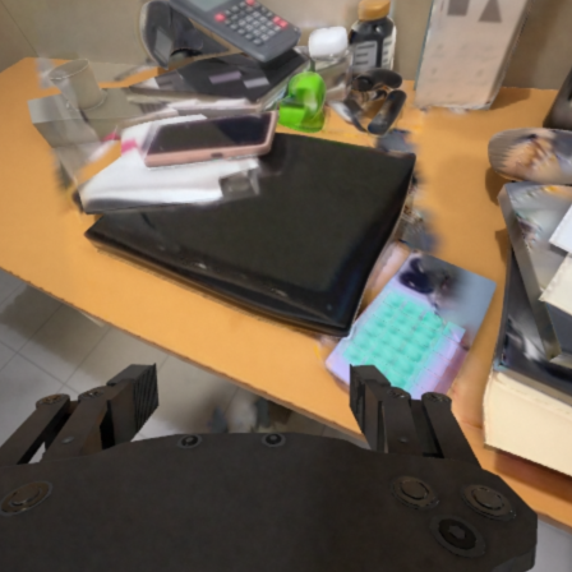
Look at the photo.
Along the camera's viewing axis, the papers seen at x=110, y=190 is 0.38 m out.
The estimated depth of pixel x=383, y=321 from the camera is 0.26 m.
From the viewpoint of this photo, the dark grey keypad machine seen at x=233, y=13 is 0.44 m away.
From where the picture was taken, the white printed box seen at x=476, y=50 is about 0.37 m away.
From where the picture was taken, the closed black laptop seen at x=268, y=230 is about 0.32 m away.
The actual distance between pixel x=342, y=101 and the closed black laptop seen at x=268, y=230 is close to 0.29 m.
